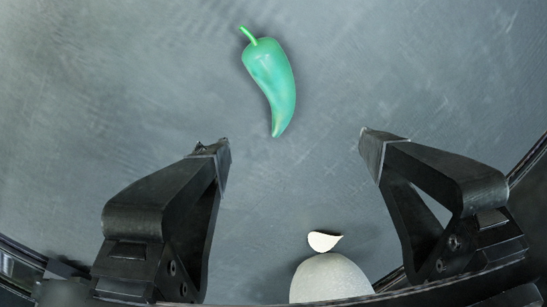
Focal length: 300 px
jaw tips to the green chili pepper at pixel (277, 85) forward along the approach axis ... 7.1 centimeters
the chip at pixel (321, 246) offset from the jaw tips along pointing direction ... 9.4 centimeters
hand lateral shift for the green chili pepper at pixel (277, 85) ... Left 0.5 centimeters
